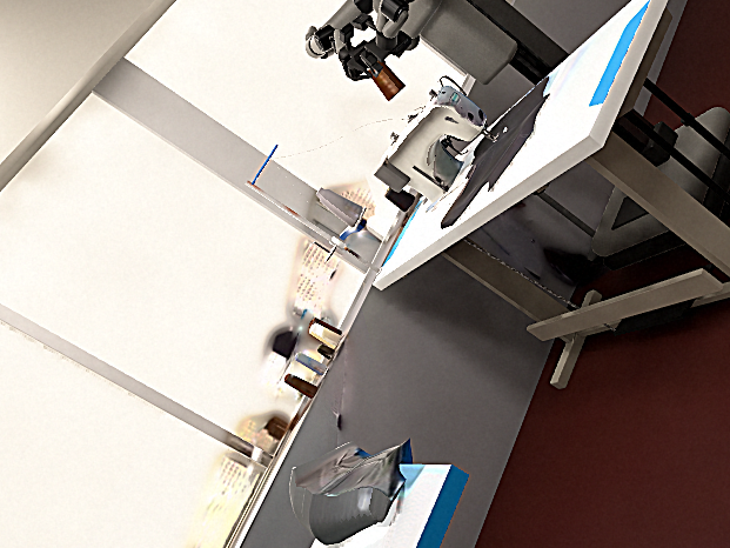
Please identify which of the point at x=390, y=26 and the point at x=488, y=57 is nearest the camera. The point at x=390, y=26
Need depth of the dark cloth located at x=488, y=159 from the camera. Approximately 190 centimeters
What distance separates the point at x=468, y=57 from the camera? Approximately 219 centimeters
Is distance camera to the point at x=457, y=209 smaller than 400 centimeters? Answer yes or no. Yes
quick q: the point at x=440, y=2 under 260 centimeters from the cam? Answer yes or no. Yes
The point at x=473, y=64 is how far from the camera? Approximately 220 centimeters
